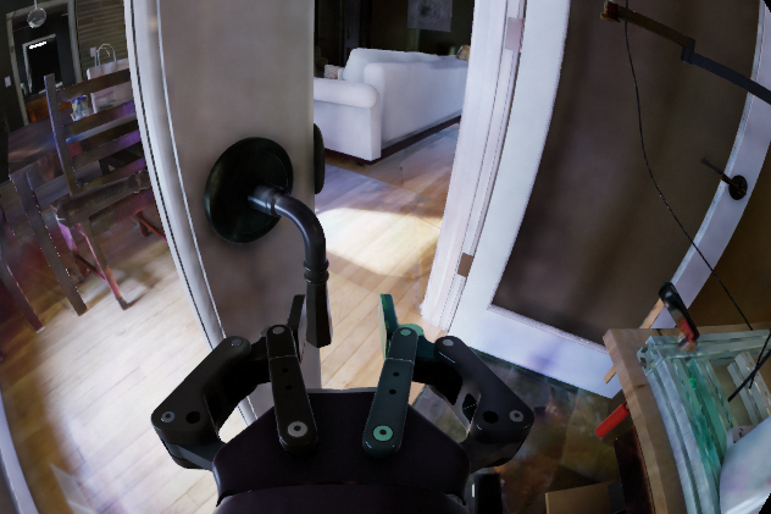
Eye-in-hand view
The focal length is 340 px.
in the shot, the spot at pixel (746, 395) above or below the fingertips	Below
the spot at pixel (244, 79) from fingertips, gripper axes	0.054 m to the left, then 0.128 m up, then 0.023 m forward
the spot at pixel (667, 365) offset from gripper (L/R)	0.388 m to the right
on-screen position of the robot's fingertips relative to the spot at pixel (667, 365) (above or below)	Above
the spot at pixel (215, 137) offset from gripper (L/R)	0.069 m to the left
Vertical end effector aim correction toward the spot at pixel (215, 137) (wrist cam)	Up
